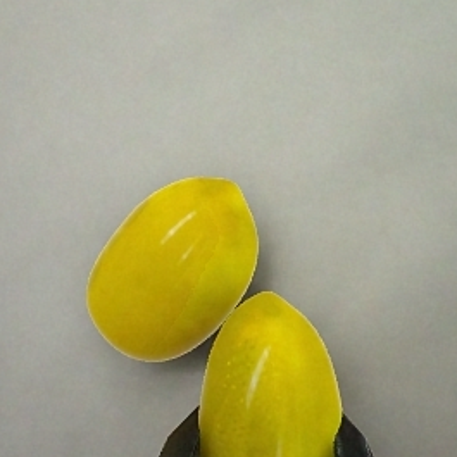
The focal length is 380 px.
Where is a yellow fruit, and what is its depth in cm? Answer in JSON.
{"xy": [285, 440], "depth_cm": 8.7}
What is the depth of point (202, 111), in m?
0.20
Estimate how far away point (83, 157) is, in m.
0.20
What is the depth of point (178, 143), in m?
0.19
